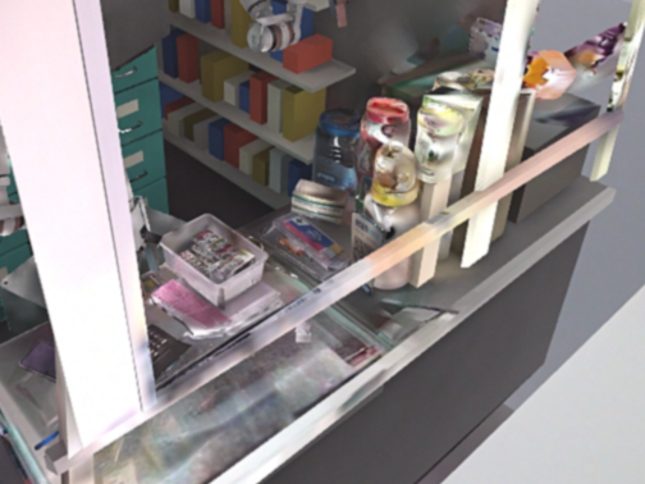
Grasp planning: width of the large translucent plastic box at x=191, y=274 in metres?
Something like 0.23 m.
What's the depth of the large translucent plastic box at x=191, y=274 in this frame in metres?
The depth is 1.81 m.
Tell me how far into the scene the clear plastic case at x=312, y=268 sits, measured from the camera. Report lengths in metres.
That's 1.91 m.
